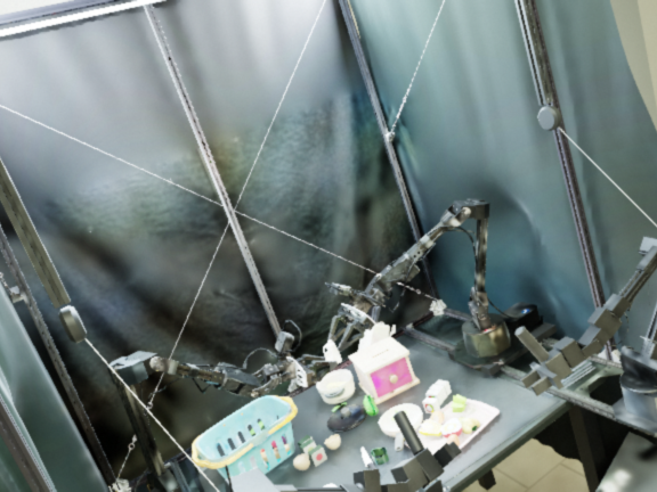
If I'm looking through this camera, how far away is the wooden box near x=374, y=375?
5.3 feet, roughly.
What's the camera's distance to the light blue basket near x=224, y=432?
Maybe 5.1 feet.
Say how far the light blue basket near x=224, y=432 is from the wooden box near x=374, y=375.
Straight line: 1.5 feet.
Please tell me whether the spot at x=253, y=451 or the spot at x=615, y=146 is farther from the camera.
The spot at x=253, y=451, it's more distant.
Let me know the depth of the spot at x=467, y=361.
The camera is 5.2 feet from the spot at x=467, y=361.
